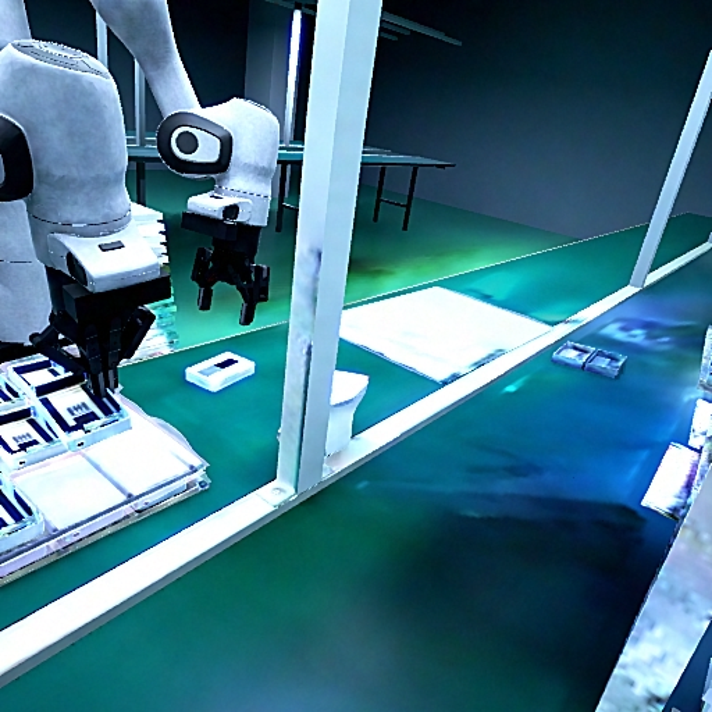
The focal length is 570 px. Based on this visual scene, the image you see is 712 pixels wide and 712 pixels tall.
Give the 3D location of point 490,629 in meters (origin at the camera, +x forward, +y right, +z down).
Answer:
(0.602, 0.142, 0.289)

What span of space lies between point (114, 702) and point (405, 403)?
63.3 cm

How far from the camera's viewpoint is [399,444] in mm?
907

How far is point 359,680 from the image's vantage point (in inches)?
20.77

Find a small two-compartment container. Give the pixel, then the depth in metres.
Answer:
[568,358], 1.306 metres

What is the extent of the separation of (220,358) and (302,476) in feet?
1.226

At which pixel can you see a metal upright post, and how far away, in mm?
[308,324], 640 mm

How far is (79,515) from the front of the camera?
612mm

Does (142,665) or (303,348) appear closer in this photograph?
(142,665)

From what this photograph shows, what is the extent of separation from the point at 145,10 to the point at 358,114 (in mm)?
447

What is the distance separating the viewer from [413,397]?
1031 millimetres

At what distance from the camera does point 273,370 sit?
1.047 metres

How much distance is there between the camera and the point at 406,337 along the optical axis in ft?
4.220

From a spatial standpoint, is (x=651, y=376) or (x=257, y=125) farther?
(x=651, y=376)

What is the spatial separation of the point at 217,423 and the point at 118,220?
410 mm

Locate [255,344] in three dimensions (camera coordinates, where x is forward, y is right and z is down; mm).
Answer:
(1143, -202, -24)

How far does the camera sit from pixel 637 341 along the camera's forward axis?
1.550m

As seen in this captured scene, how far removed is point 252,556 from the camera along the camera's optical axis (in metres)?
0.647

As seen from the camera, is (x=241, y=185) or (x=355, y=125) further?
(x=241, y=185)
